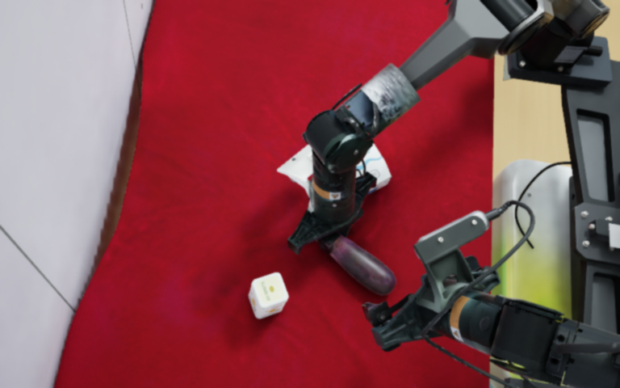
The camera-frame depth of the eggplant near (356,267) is 95.4 centimetres.
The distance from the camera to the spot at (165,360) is 90.3 centimetres.
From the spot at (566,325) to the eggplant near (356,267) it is 41.9 centimetres.
